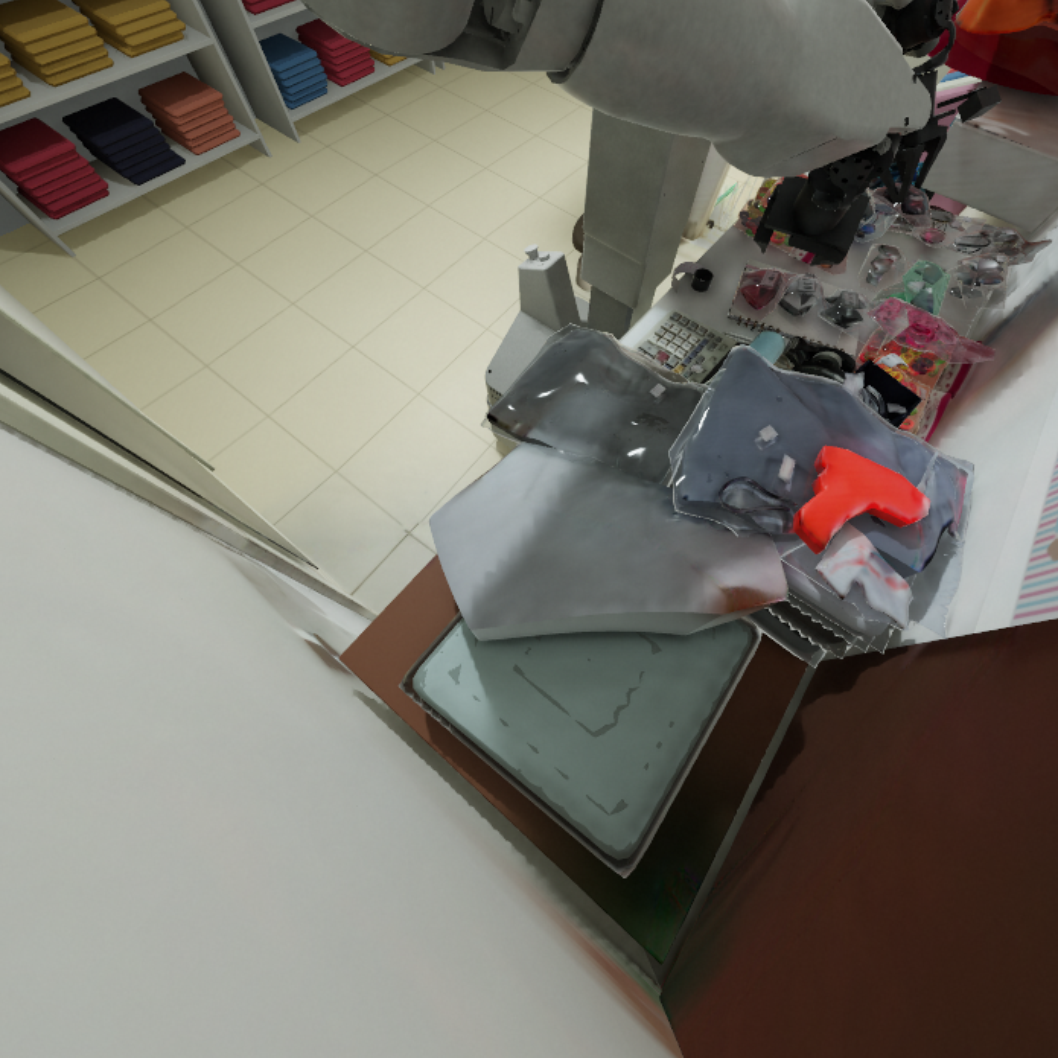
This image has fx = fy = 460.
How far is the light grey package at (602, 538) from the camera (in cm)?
44.8
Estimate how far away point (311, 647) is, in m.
0.549
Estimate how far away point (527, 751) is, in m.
0.417
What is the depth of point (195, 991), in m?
0.127
